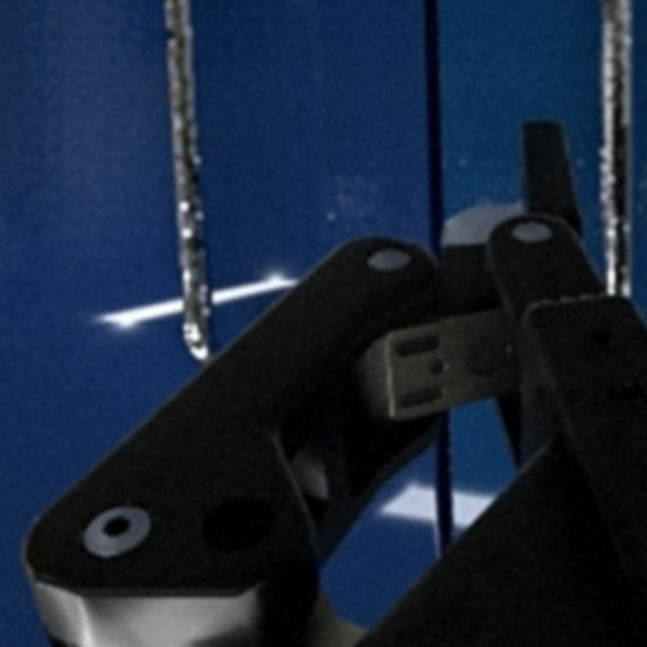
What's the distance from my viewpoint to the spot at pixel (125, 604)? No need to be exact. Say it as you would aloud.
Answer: Three inches.
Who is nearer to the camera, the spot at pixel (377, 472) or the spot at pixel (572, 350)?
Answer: The spot at pixel (572, 350).
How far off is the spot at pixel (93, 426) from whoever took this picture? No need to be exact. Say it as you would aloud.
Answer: Thirteen inches.
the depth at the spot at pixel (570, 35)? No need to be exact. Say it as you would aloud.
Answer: Eight inches.
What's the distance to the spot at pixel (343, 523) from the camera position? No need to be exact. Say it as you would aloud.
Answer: Five inches.
